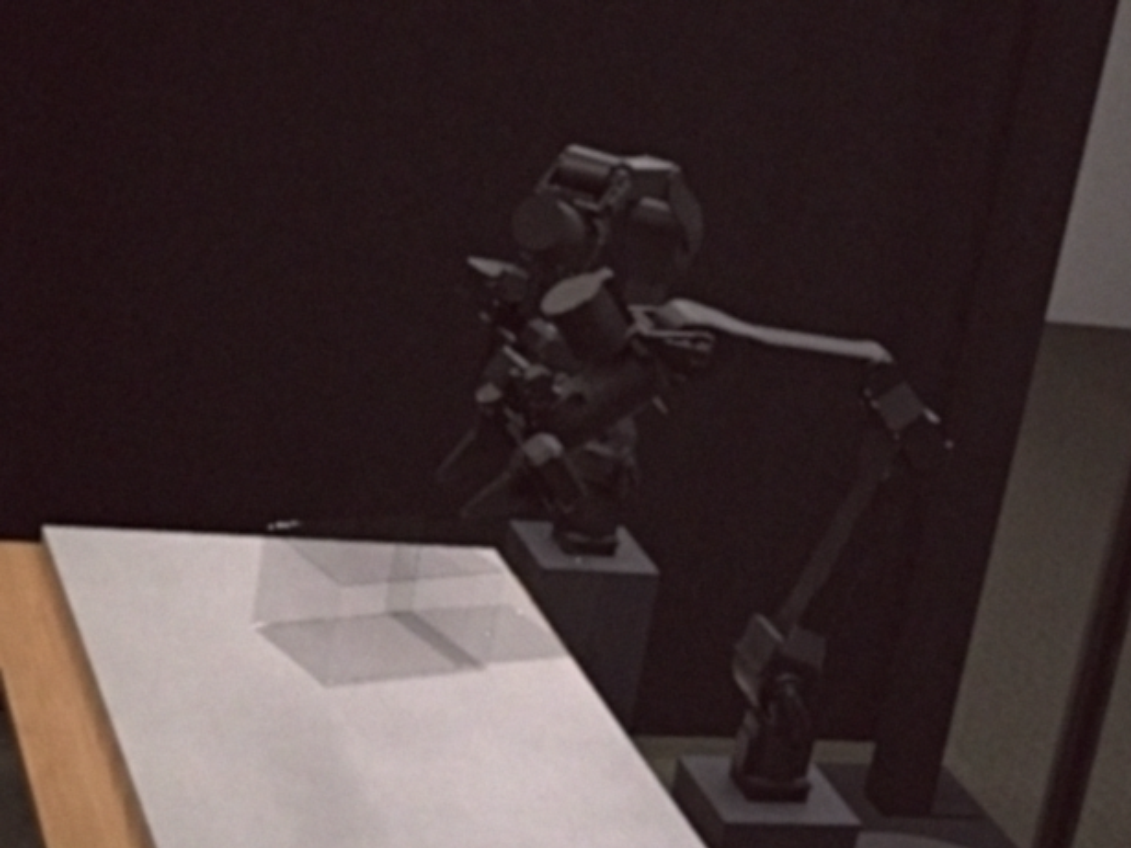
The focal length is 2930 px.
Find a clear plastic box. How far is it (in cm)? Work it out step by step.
Position in the image: (523, 596)
Edge pixels: (252, 609), (601, 585)
Apparent size = √((601 − 252)² + (609 − 585)²) = 350 px
Actual size ≈ 35.6 cm
Distance from the camera = focal length × actual size / apparent size = 2930 × 35.6 / 350 = 298.0 cm
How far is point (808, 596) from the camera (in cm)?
274.8
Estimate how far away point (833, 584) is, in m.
2.744
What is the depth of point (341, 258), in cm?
404.0
